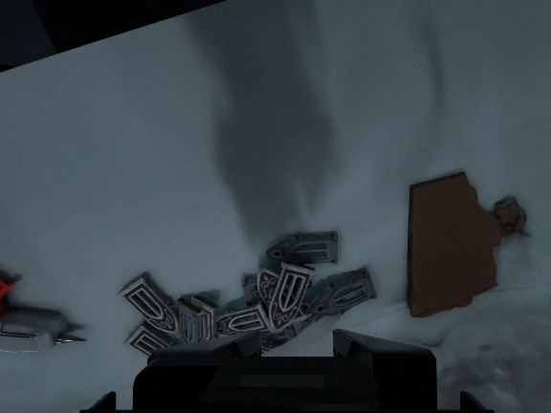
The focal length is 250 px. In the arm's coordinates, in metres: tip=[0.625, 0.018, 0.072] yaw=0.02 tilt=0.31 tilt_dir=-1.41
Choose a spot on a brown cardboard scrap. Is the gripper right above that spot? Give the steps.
Brown cardboard scrap: at (436, 235)
Going straight down, the gripper lands at: (296, 250)
Offset right in the picture ≈ 0.154 m
Offset up in the picture ≈ 0.017 m
Picture right, in the arm's axes = (cos(yaw), sin(yaw)) = (cos(0.02), sin(0.02)) = (1.000, 0.020)
Picture up, in the arm's axes = (-sin(yaw), cos(yaw)) = (-0.020, 1.000)
Move = offset right · picture right + offset up · picture up = 0.154 · (1.000, 0.020) + 0.017 · (-0.020, 1.000) = (0.154, 0.020) m
Goal = tip + move = (0.625, 0.018) + (0.154, 0.020) = (0.779, 0.038) m
Length of the move = √(0.154² + 0.020²) = 0.155 m
Lined up (within 0.02 m)? 0.155 ≥ 0.02, so no
